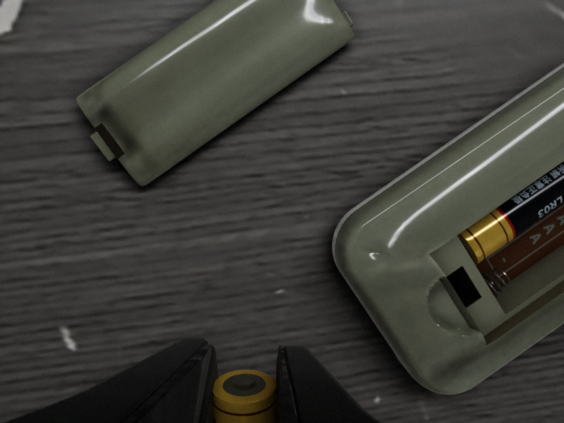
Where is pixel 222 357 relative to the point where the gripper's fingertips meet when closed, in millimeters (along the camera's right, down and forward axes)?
(-9, 8, 39)

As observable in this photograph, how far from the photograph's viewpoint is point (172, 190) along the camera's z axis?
114 millimetres

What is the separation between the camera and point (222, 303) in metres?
0.118

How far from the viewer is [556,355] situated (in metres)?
0.130

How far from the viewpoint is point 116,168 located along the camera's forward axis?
11.2 cm

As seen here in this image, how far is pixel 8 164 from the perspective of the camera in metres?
0.109

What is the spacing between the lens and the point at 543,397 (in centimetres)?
13.1

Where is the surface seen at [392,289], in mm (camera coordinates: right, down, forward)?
(23, 16, 101)

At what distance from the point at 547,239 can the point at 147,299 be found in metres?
0.096

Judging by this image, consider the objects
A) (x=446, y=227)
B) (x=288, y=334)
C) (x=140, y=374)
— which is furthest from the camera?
(x=288, y=334)

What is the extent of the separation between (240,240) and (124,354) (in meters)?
0.039

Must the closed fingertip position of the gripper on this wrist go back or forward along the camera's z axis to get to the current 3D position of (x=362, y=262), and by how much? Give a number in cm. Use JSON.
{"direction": "forward", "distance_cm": 2.2}

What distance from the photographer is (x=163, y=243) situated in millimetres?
115

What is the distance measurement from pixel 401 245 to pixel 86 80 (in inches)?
3.09

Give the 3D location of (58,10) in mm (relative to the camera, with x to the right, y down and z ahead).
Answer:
(-49, -44, 107)

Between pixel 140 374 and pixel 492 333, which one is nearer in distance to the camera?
pixel 140 374

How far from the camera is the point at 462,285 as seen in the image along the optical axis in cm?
11.2

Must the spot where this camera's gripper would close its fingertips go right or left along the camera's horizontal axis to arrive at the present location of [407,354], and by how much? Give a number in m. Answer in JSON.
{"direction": "right", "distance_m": 0.034}

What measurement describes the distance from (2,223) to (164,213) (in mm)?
36

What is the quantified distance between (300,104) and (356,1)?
27 mm

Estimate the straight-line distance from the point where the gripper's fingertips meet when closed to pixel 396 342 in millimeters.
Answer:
40

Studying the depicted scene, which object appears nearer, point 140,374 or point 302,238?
point 140,374

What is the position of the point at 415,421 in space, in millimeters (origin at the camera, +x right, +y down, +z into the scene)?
(35, 55, 128)

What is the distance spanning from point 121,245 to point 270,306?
3.9 centimetres

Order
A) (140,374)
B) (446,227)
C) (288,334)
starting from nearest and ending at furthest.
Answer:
(140,374), (446,227), (288,334)

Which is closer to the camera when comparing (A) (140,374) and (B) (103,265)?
(A) (140,374)

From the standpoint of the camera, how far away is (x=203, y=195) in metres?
0.115
